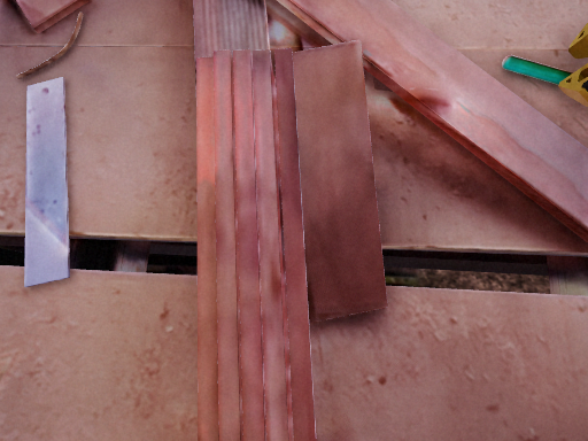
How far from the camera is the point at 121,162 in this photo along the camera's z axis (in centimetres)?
31.5

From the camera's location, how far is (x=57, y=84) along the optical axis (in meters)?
0.334

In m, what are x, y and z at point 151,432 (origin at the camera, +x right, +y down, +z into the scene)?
(-0.108, 0.161, 0.261)

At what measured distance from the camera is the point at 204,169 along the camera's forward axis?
185 millimetres

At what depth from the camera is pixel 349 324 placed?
272 mm

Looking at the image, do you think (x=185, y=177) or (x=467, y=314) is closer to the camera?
(x=467, y=314)

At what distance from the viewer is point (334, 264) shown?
0.264 meters

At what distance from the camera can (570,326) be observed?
263mm

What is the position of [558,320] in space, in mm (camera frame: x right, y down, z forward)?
(204, 77, 265)

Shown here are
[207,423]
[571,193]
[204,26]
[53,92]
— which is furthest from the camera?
[53,92]

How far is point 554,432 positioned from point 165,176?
36.4 cm

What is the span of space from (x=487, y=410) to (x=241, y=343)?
206mm

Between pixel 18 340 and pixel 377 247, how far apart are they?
299mm

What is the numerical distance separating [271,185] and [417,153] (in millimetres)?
177

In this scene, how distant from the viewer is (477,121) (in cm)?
27.7

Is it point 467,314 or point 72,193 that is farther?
point 72,193

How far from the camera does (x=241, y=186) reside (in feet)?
0.587
